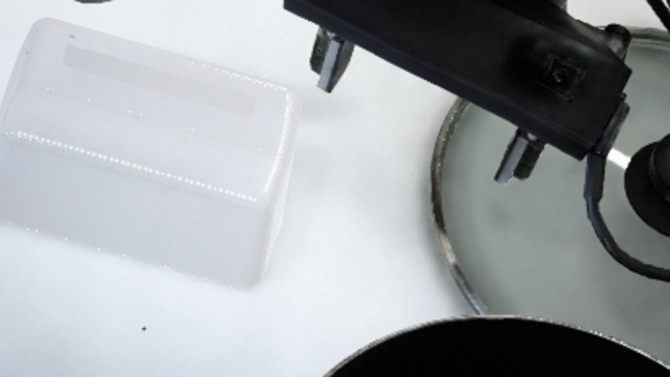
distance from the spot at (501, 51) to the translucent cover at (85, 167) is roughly 0.3 m
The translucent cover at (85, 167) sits 1.3 m from the camera.
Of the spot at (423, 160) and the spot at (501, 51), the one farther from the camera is the spot at (423, 160).
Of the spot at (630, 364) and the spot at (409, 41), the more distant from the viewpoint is the spot at (630, 364).
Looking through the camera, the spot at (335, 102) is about 1.4 m away.
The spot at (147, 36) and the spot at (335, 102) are 0.1 m apart.
